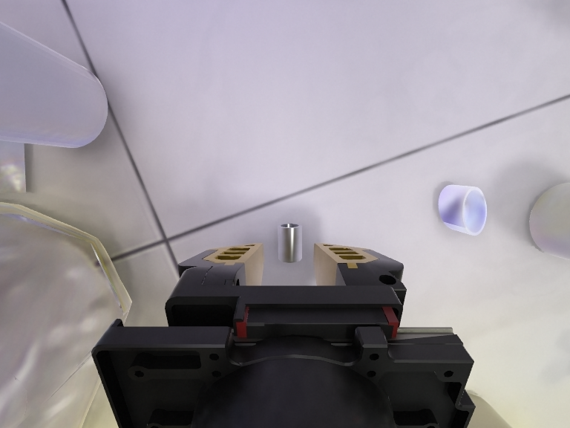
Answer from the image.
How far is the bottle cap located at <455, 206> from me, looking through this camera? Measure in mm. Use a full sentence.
In this image, the depth of the bottle cap located at <455, 206> is roughly 177 millimeters.
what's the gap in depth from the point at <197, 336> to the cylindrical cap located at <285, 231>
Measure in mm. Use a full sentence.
The depth gap between the point at <197, 336> and the farther cylindrical cap located at <285, 231> is 110 millimeters.
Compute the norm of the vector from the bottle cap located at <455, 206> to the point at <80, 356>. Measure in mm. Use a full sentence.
The vector from the bottle cap located at <455, 206> to the point at <80, 356> has a length of 226 millimeters.
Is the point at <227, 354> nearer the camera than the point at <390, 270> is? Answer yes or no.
yes
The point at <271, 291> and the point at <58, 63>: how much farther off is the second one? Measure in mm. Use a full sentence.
The point at <58, 63> is farther from the camera than the point at <271, 291> by 56 millimeters.
